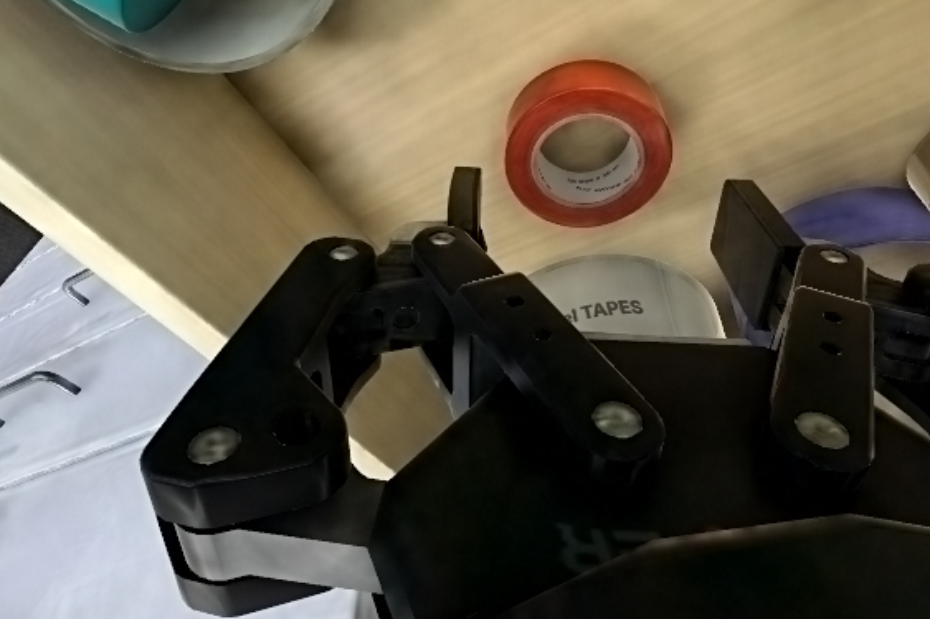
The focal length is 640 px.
Check whether the width of the small red tape roll near (565, 88) is under 3.9 centimeters. Return a boolean.
false
Tell me how far into the scene the drawer near (9, 344) sits, measured from the camera. (in centimetres) Leave out the unit.
69.1
